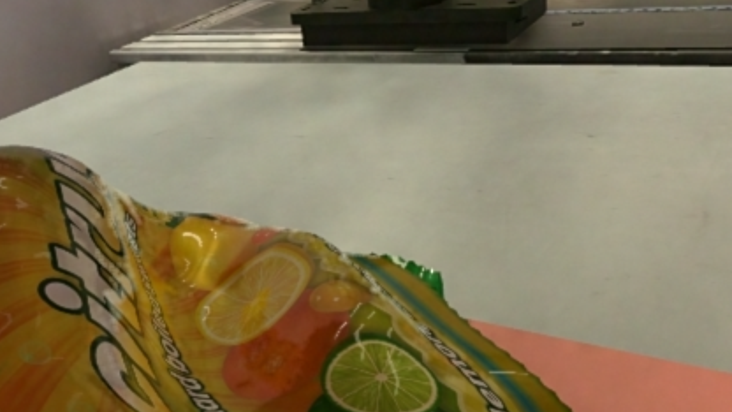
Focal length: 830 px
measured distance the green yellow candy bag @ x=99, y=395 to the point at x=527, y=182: 0.317 m
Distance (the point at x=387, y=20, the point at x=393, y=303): 0.553 m
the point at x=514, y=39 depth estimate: 0.667 m
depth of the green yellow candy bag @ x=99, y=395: 0.114 m
